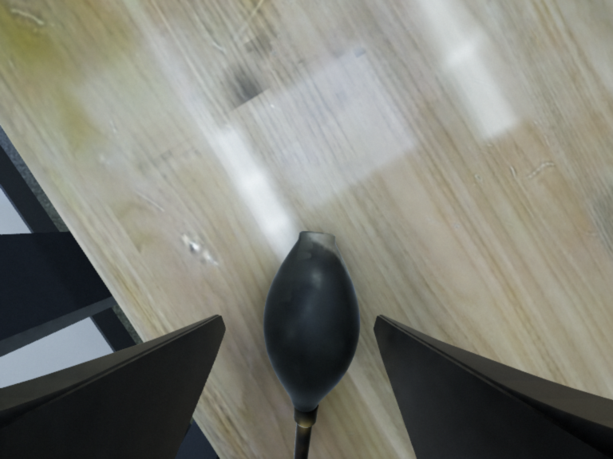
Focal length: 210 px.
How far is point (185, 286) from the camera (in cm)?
14.1
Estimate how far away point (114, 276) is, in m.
0.139
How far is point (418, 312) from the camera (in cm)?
14.6
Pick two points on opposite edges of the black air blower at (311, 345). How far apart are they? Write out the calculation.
Physical span ≈ 10.3 cm
Endpoints: (311, 231), (311, 429)
Apparent span = 429 - 231 = 198 px
